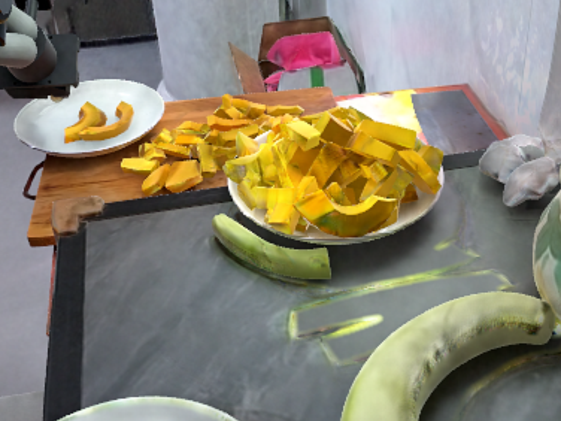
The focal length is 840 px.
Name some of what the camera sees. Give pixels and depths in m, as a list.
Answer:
- long curved green gourd (491, 323): 0.611 m

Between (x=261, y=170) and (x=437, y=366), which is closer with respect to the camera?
(x=437, y=366)

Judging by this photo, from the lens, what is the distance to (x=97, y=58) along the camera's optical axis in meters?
2.74

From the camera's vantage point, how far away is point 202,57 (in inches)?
89.69

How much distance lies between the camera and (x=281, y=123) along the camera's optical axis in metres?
0.80

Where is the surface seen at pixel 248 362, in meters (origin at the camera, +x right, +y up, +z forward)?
(-0.024, -0.116, 0.647)

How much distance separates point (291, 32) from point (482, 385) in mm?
1652

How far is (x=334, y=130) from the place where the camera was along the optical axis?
0.74 metres

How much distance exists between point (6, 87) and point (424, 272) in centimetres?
55.5

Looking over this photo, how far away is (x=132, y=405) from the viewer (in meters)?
0.59

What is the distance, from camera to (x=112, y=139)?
1132mm

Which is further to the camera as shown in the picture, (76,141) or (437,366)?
(76,141)

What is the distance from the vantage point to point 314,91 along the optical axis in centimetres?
122.1

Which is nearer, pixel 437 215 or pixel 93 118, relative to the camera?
pixel 437 215

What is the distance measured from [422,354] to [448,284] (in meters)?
0.14

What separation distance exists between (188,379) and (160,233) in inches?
7.26

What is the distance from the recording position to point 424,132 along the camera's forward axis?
114.6 cm

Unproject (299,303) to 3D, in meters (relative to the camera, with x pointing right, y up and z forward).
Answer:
(0.016, -0.077, 0.695)
